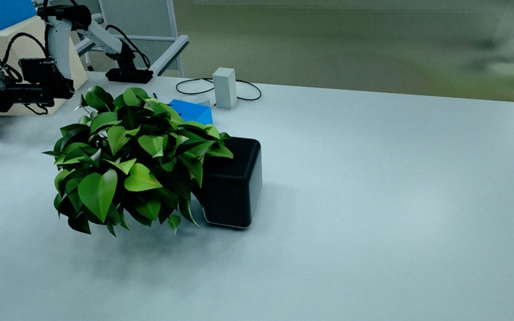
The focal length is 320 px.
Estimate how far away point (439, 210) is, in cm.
78.5
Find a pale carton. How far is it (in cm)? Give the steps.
Pixel: (225, 84)
Opposite edges: (223, 67), (226, 108)
Apparent span = √((226 − 223)² + (108 − 67)²) = 41 px
Real span ≈ 14.6 cm
Depth = focal length × real span / apparent span = 320 × 14.6 / 41 = 114.0 cm
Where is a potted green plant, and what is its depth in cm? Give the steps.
Pixel: (133, 168)
Opposite edges: (102, 224), (163, 103)
Apparent span = √((163 − 102)² + (224 − 103)²) = 136 px
Real span ≈ 26.4 cm
Depth = focal length × real span / apparent span = 320 × 26.4 / 136 = 62.1 cm
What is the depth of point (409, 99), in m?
1.184
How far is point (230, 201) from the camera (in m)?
0.693
